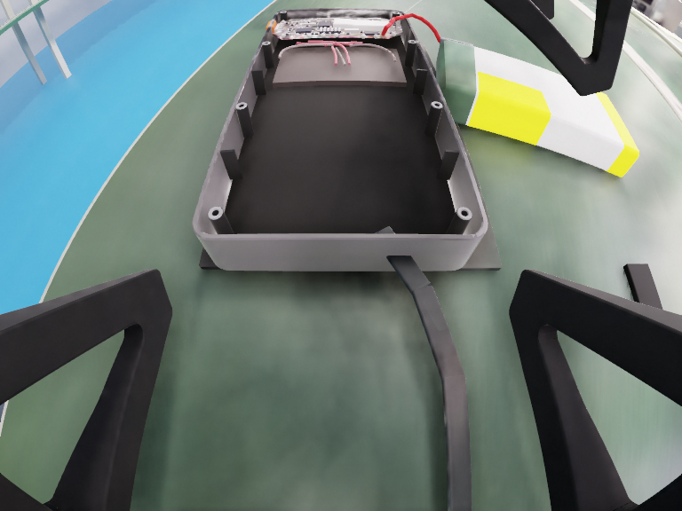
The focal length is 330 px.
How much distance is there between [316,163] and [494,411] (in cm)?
9.7

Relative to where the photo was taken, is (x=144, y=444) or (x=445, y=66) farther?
(x=445, y=66)

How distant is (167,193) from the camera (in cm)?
11.8

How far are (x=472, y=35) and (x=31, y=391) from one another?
329 mm

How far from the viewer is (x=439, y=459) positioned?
2.89 inches

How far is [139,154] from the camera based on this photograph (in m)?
0.131

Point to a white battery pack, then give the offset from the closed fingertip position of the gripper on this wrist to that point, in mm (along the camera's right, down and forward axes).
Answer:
(518,91), offset (79, -82, 44)

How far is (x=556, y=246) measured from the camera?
10.6 centimetres

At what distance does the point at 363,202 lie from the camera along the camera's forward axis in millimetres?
103

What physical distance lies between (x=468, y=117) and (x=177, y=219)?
0.127 m

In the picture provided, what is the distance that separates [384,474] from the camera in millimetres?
72

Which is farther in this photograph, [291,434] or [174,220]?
[174,220]

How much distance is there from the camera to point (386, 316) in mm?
94

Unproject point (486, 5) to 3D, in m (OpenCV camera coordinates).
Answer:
(0.151, -0.260, 0.253)

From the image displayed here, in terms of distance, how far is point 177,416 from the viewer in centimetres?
7.8

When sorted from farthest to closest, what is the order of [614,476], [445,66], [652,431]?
[445,66] → [652,431] → [614,476]

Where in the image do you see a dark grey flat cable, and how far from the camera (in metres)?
(455,435), 0.066 metres

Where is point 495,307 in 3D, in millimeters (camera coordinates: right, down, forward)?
(48, 16, 95)

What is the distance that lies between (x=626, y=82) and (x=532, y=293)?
0.308 m

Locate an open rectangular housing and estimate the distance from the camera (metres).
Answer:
(317, 174), 0.110 metres
